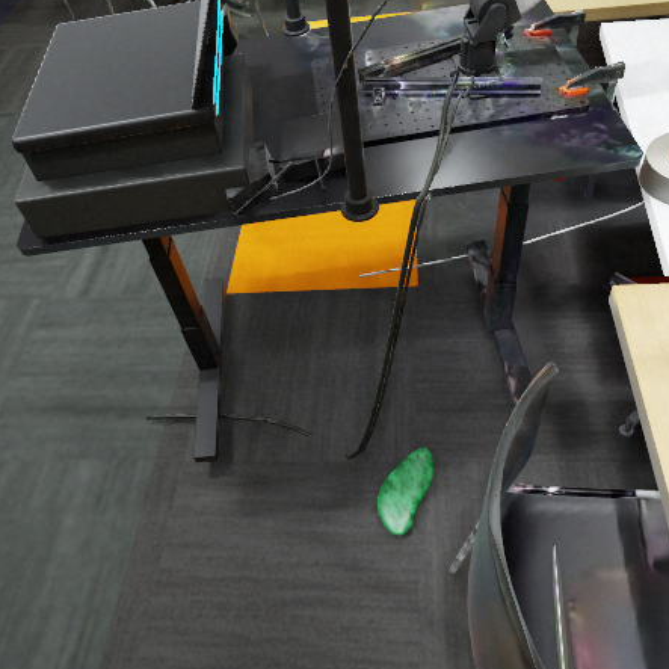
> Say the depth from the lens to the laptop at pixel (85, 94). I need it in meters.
1.00
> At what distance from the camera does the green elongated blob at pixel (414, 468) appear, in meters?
1.56
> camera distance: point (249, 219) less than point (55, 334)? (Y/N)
Y
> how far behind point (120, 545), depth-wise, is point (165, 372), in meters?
0.34
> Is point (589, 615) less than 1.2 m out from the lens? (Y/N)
Y
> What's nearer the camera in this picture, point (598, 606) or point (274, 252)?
point (598, 606)
